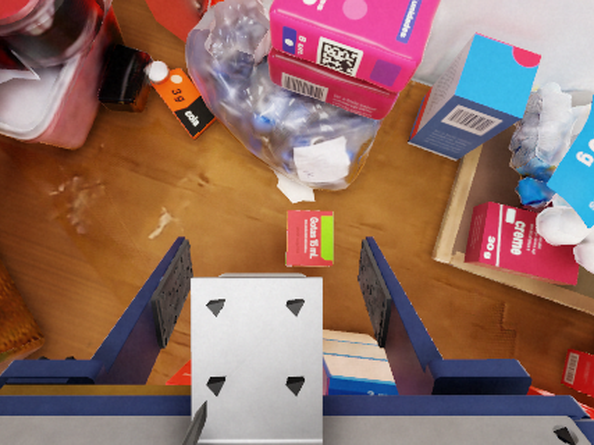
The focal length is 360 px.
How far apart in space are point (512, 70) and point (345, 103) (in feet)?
0.402

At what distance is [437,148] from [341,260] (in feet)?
0.461

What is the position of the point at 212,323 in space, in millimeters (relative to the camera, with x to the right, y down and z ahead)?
(-18, 21, 74)

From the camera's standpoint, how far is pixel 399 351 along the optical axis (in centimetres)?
12.9

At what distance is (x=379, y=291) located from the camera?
0.148m

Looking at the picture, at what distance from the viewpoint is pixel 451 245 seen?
0.337 m

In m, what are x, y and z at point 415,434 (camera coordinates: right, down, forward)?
(0.026, 0.046, 0.079)

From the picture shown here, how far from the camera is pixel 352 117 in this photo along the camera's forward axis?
0.288 meters

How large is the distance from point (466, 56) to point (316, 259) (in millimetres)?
183

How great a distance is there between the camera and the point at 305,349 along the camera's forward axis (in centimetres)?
7.5

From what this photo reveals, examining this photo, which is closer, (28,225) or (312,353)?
(312,353)

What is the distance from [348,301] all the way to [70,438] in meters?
0.281

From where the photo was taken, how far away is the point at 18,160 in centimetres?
34.6

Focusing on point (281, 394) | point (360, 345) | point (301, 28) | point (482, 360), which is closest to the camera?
point (281, 394)

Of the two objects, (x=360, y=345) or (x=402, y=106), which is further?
(x=402, y=106)

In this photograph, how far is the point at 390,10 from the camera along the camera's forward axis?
206mm

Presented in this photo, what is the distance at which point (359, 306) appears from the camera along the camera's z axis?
0.339 m
